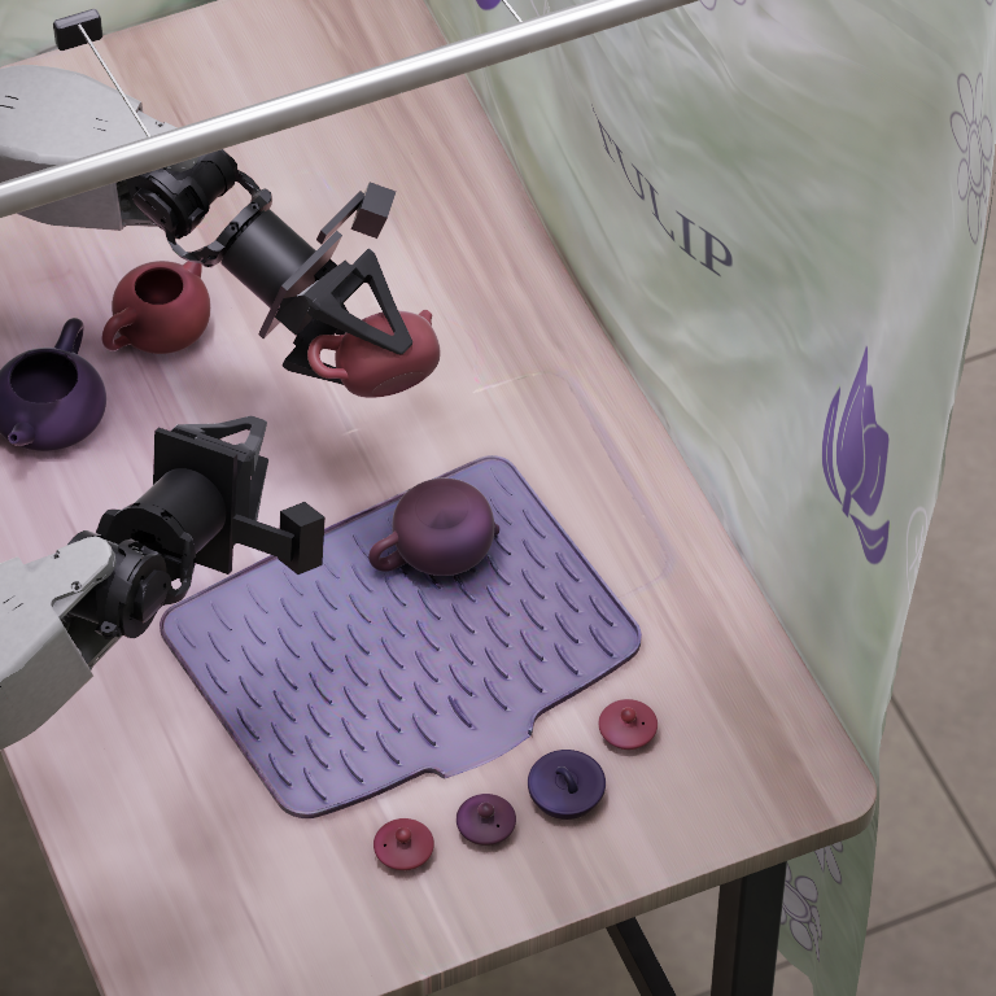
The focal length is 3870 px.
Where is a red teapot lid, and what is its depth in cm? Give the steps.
Pixel: (407, 834)
Edge pixels: (373, 844), (434, 844)
Span in the image = 434 - 373 = 61 px
Real span ≈ 4.6 cm
Depth = focal length · real span / span in the image = 3870 · 4.6 / 61 = 291.8 cm
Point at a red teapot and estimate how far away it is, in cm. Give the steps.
Pixel: (376, 370)
Edge pixels: (321, 376), (438, 339)
Span in the image = √((438 - 321)² + (376 - 339)²) = 123 px
Real span ≈ 9.4 cm
Depth = focal length · real span / span in the image = 3870 · 9.4 / 123 = 295.8 cm
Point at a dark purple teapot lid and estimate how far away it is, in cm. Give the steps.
Pixel: (562, 783)
Edge pixels: (528, 784), (605, 784)
Span in the image = 605 - 528 = 77 px
Real span ≈ 5.9 cm
Depth = focal length · real span / span in the image = 3870 · 5.9 / 77 = 296.5 cm
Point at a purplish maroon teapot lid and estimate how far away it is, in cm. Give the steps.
Pixel: (492, 817)
Edge pixels: (456, 819), (515, 819)
Span in the image = 515 - 456 = 59 px
Real span ≈ 4.5 cm
Depth = focal length · real span / span in the image = 3870 · 4.5 / 59 = 295.2 cm
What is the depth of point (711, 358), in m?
3.031
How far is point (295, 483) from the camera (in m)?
3.130
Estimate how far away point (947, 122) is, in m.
2.539
